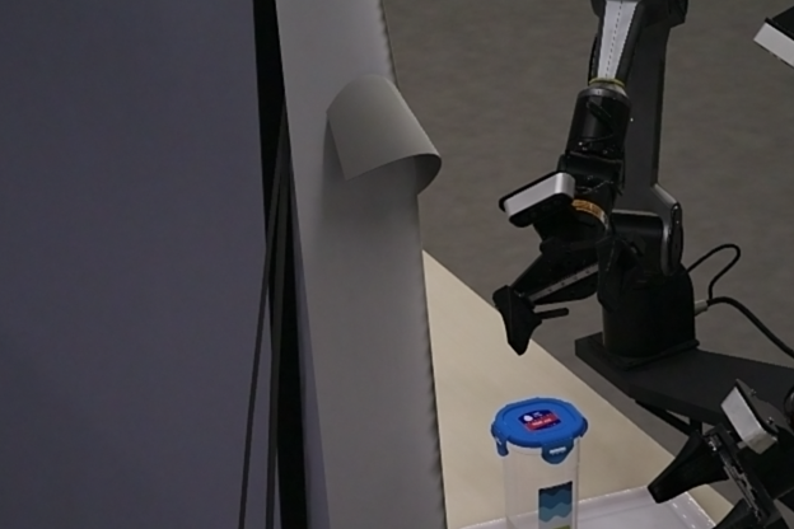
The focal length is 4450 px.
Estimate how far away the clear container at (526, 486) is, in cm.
438.8
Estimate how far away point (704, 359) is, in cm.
469.3
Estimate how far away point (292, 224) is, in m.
3.469
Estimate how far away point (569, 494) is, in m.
4.326
